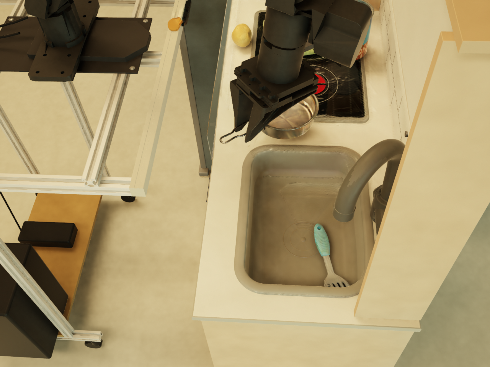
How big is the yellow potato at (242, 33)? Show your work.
Actual size: about 3.7 cm
Opposite edges: (234, 42), (249, 28)
Apparent size = sqrt((249 - 234)^2 + (42 - 28)^2) = 21 px
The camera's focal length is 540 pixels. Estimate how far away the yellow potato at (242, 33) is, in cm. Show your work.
Depth = focal length * actual size / apparent size = 540 * 3.7 / 21 = 95.1 cm
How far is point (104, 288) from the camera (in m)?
1.44
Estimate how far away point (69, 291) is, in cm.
134.3
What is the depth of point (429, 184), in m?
0.43
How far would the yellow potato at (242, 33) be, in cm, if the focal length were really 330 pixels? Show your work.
Depth = focal length * actual size / apparent size = 330 * 3.7 / 21 = 58.1 cm
